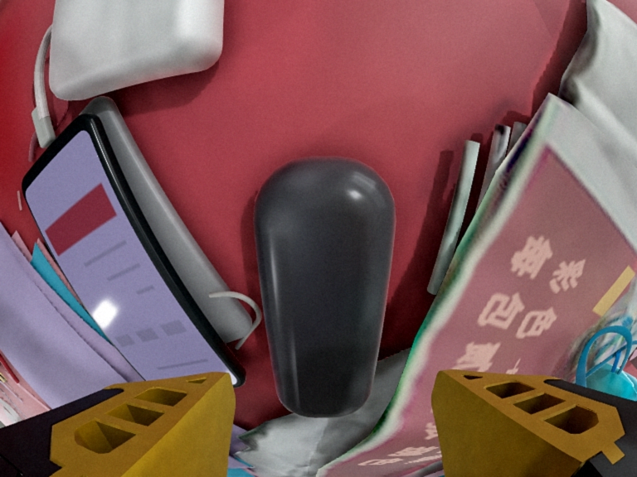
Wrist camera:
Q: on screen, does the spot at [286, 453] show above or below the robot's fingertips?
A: below
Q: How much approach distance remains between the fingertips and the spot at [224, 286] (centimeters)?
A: approx. 5.1 centimeters
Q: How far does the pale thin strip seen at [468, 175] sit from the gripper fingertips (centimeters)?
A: approx. 9.1 centimeters
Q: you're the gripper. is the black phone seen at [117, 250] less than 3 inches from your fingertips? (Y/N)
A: N
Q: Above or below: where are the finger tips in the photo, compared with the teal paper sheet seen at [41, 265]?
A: below
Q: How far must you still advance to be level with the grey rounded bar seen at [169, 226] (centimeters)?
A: approx. 4.2 centimeters
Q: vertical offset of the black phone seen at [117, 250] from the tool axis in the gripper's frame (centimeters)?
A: up by 3.7 centimeters
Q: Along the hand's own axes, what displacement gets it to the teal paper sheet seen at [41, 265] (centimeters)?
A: left by 18.4 centimeters, up by 2.2 centimeters, forward by 5.0 centimeters
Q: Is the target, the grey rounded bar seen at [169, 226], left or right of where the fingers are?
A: left
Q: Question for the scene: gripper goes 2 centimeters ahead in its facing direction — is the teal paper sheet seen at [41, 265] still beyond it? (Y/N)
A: Y
